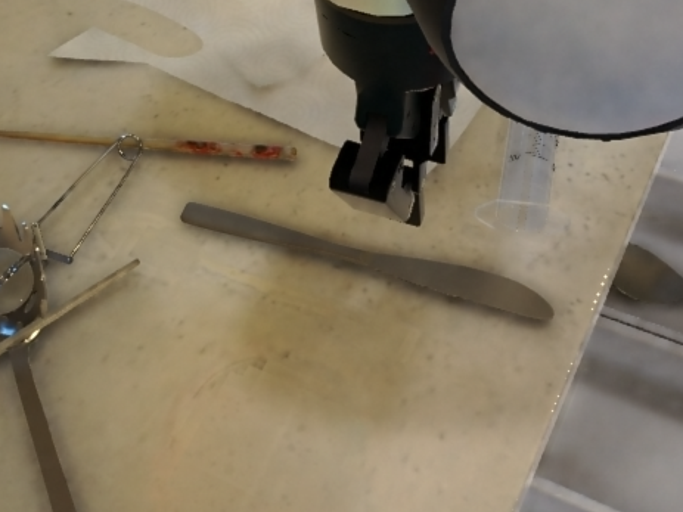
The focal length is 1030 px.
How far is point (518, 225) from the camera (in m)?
0.596
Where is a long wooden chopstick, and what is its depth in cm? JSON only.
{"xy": [11, 341], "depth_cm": 58.9}
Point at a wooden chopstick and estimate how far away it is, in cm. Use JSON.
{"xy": [223, 149], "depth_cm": 65.5}
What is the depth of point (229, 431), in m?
0.557
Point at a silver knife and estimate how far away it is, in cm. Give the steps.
Position in the image: (503, 294)
Edges: (186, 206), (551, 306)
Size in pixels = √((551 − 186)² + (306 − 206)²) = 378 px
Actual size ≈ 22.3 cm
Distance from the camera = focal length × actual size ÷ size in pixels = 1030 × 22.3 ÷ 378 = 60.8 cm
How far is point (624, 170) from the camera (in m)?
0.604
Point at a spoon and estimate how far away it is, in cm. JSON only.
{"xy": [635, 273], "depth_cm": 73.9}
